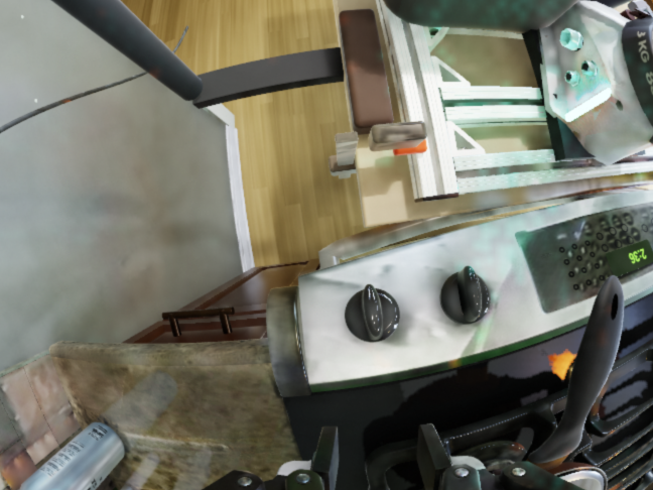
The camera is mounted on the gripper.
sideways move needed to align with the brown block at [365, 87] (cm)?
0.3 cm left.
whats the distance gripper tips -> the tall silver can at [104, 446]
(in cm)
32.4 cm.
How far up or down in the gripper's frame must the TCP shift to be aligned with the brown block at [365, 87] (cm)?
25.5 cm up.
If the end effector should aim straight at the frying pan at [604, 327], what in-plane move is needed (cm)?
13.1 cm right; 4.3 cm up.
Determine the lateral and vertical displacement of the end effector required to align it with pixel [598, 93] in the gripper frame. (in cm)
22.6 cm right; 24.0 cm up.
